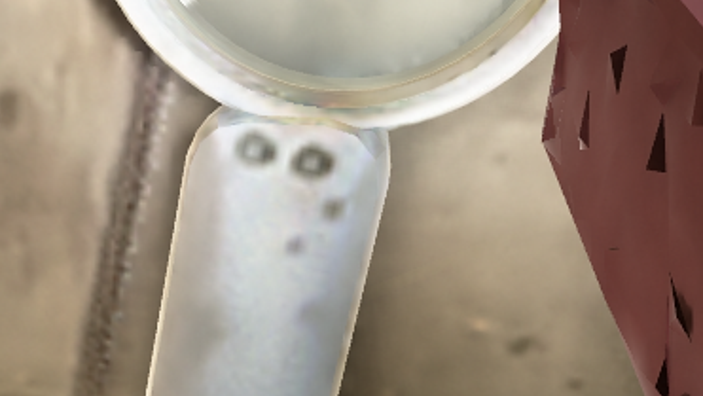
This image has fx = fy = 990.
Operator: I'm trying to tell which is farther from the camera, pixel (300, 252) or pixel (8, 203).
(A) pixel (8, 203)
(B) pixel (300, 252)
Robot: A
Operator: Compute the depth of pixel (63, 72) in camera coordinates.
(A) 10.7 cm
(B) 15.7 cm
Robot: B
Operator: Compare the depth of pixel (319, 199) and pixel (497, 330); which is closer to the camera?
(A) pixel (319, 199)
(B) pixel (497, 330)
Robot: A
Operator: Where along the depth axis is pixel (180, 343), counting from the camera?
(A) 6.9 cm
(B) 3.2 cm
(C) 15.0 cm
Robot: C
